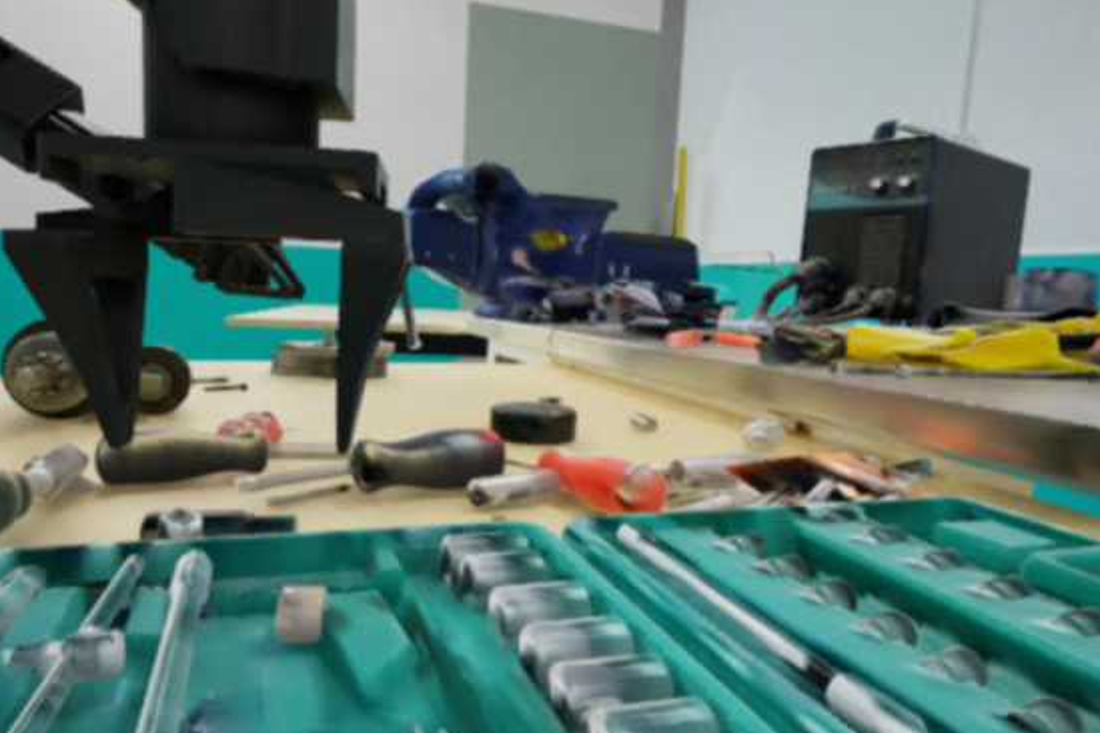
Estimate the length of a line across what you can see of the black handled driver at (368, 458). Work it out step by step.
Physical size ≈ 2.6 cm
Edge pixels: (368, 439), (370, 494)
Size in pixels = √((370 - 368)² + (494 - 439)²) = 55 px
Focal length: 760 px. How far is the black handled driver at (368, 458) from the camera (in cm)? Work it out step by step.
Depth = focal length · physical size / size in pixels = 760 · 2.6 / 55 = 35.9 cm
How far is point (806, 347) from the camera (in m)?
0.616
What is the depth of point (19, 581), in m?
0.198
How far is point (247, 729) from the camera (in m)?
0.160
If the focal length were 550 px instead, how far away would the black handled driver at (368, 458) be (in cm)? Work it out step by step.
Depth = focal length · physical size / size in pixels = 550 · 2.6 / 55 = 26.0 cm
